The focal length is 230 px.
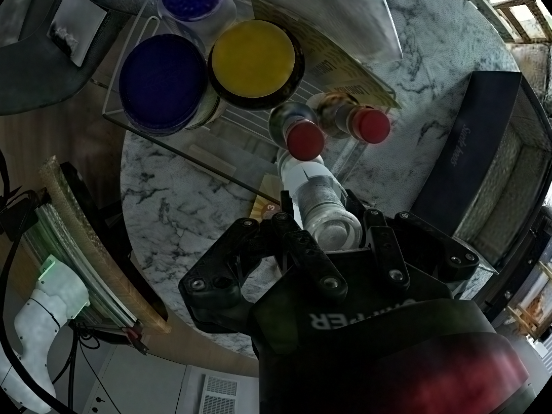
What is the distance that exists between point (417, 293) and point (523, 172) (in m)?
0.572

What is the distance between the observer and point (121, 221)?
1.919ft

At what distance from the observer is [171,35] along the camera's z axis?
13.5 cm

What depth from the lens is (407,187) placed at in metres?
0.351

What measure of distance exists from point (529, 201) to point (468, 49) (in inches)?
13.57

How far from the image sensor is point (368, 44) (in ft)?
0.301

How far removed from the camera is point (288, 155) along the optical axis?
236 mm

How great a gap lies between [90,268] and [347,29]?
706 millimetres

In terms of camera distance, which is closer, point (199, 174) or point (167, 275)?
point (199, 174)

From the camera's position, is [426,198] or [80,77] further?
[80,77]

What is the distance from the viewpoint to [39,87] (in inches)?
14.22

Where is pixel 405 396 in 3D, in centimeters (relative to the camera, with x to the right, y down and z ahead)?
(2.0, 3.0, 2.3)

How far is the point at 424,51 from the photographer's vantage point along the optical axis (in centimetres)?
24.6

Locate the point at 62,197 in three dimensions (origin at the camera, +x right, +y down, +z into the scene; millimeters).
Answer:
(-509, -15, 377)

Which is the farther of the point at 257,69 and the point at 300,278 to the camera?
the point at 257,69

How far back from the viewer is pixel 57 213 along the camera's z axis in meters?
0.393

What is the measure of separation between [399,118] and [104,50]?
79.7cm
